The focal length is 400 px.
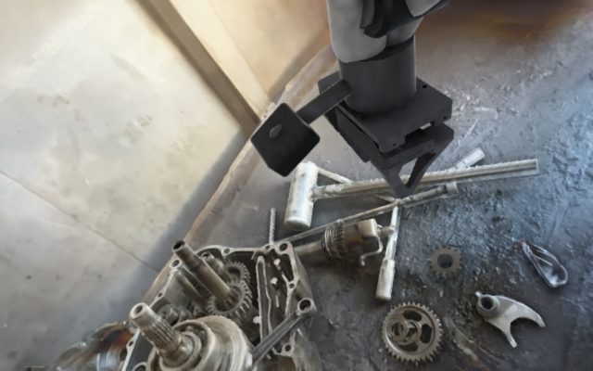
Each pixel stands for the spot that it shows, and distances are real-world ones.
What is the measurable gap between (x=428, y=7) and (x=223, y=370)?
32.7 centimetres

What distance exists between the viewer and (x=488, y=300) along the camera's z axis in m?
0.420

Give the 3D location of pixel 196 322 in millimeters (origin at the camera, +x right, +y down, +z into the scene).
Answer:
(-94, 129, 376)

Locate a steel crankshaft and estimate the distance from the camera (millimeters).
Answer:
(202, 348), 357 millimeters

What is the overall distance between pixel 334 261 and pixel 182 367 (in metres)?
0.240

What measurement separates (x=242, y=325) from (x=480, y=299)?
0.255m

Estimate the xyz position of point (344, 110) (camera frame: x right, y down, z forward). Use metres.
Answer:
(0.038, -0.060, 0.318)

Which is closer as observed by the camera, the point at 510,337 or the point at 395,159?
the point at 395,159

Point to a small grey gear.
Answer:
(449, 274)

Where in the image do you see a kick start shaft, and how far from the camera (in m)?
[354,243], 0.497 m

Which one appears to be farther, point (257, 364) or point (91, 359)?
point (91, 359)

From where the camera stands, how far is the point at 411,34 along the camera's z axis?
0.277 metres

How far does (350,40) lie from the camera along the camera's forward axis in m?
0.250

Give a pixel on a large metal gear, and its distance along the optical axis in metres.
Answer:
(394,349), 0.431 metres

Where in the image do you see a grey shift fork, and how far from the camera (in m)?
[501,317], 0.410 m

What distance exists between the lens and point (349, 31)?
0.786 feet

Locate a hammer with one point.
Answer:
(306, 193)

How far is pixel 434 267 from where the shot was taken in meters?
0.456

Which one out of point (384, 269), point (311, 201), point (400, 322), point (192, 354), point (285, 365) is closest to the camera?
point (192, 354)

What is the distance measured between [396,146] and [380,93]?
40mm

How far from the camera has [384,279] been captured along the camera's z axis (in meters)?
0.475

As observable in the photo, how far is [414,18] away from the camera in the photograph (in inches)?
8.98

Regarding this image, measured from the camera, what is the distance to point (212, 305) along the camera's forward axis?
434 mm
